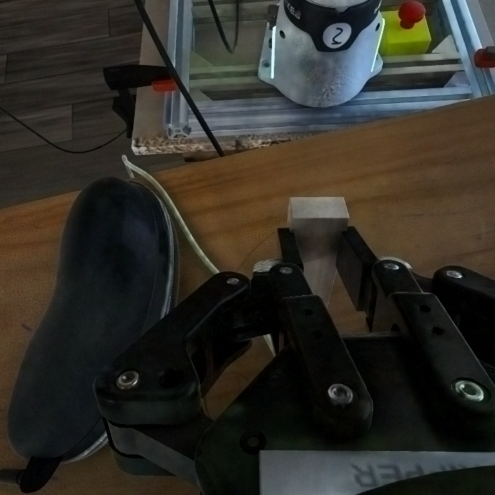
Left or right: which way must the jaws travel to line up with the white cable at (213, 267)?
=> To bring the tool in line with the white cable at (213, 267), nudge it left.
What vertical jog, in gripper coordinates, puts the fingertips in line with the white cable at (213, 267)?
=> The up/down offset of the white cable at (213, 267) from the tool axis, in the gripper frame, is 4.4 centimeters down.
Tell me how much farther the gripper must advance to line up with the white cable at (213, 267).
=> Counting only the direction the gripper points, the white cable at (213, 267) is ahead of the jaw tips by 5.8 centimeters.
